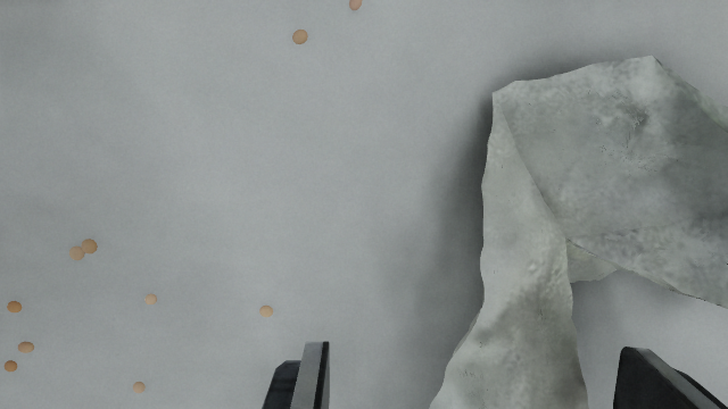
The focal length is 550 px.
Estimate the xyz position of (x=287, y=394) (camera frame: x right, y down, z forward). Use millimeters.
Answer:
(-18, 44, 128)

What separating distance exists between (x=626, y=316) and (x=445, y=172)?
76mm

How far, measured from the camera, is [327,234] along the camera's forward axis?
17.3 centimetres

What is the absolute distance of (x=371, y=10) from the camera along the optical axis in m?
0.159

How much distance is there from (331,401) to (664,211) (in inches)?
4.64

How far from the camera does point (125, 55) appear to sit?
0.162m

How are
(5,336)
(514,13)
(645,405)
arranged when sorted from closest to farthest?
(645,405)
(514,13)
(5,336)

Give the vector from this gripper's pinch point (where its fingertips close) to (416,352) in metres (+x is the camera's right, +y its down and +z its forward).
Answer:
(-0.012, 0.004, 0.018)

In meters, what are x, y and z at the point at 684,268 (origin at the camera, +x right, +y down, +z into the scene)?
(0.083, 0.017, 0.142)

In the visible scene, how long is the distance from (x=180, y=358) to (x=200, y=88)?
88 mm

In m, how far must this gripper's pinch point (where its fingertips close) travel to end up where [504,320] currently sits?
0.020

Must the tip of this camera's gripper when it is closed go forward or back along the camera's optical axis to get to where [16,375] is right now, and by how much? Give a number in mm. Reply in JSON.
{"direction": "forward", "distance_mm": 20}

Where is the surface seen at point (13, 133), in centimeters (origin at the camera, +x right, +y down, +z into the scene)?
(-10.6, -2.1, 16.6)

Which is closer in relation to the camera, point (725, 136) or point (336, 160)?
point (725, 136)

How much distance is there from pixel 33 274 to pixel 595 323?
181 millimetres

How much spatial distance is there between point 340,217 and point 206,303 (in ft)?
0.171

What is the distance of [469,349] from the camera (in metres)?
0.152

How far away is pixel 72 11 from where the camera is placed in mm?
159

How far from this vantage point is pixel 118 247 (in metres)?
0.174

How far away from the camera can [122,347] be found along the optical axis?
0.181 metres

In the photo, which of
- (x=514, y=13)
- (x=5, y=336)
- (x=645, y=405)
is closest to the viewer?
(x=645, y=405)

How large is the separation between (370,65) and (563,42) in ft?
0.186

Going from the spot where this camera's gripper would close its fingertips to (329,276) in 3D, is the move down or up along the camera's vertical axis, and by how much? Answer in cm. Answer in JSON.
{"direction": "up", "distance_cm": 2.2}

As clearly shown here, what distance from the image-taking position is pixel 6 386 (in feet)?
0.603

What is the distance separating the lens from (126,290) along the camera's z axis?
6.95 inches

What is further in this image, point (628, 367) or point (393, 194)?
point (393, 194)
